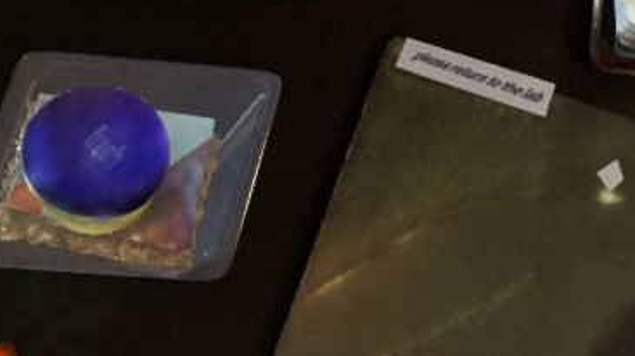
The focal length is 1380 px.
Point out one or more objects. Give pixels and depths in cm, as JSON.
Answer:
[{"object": "laptop", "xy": [488, 339], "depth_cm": 99.7}, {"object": "round tub", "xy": [96, 154], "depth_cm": 89.1}]

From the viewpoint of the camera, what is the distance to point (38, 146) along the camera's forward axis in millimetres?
888

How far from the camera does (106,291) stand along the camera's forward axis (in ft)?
3.25

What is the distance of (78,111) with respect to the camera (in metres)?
0.90

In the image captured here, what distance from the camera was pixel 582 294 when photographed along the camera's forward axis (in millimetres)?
1017

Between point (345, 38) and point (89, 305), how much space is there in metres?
0.29

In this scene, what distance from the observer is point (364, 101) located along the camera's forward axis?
3.491 ft

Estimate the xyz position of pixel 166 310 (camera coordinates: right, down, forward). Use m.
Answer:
(-0.109, 0.096, 0.994)

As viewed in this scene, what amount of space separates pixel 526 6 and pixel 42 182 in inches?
17.12

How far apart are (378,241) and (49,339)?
24.6cm

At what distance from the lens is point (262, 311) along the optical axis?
100.4 centimetres

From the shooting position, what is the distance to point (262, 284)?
1010 millimetres

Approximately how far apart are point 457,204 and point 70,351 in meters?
0.30

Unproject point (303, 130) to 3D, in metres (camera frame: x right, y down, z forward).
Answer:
(-0.011, -0.036, 1.050)

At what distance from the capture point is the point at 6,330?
3.194 feet
